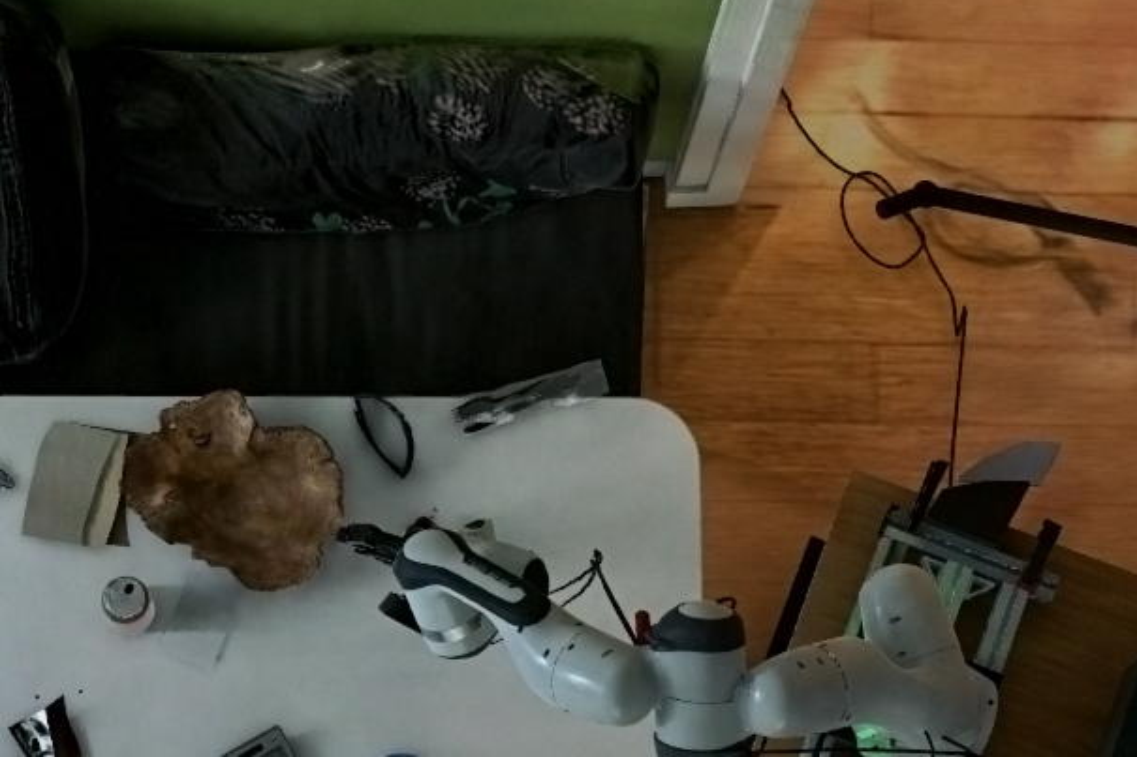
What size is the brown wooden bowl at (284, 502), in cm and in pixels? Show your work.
Real size ≈ 29.4 cm
Edges: (148, 436), (332, 538)
Apparent size = √((332 − 148)² + (538 − 436)²) = 210 px
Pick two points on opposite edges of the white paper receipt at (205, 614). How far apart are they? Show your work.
Real size ≈ 7.8 cm
Edges: (177, 603), (228, 624)
Apparent size = √((228 − 177)² + (624 − 603)²) = 55 px
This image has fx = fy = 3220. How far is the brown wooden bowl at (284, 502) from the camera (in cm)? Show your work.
Distance = focal length × real size ÷ apparent size = 3220 × 29.4 ÷ 210 = 450.8 cm
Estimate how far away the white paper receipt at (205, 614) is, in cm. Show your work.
Distance = focal length × real size ÷ apparent size = 3220 × 7.8 ÷ 55 = 456.7 cm
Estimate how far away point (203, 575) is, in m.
4.502
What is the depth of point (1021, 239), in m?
5.499
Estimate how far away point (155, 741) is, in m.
4.434
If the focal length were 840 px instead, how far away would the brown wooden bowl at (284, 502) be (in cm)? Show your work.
Distance = focal length × real size ÷ apparent size = 840 × 29.4 ÷ 210 = 117.6 cm
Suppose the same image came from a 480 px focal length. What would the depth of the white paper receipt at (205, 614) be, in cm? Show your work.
Distance = focal length × real size ÷ apparent size = 480 × 7.8 ÷ 55 = 68.1 cm
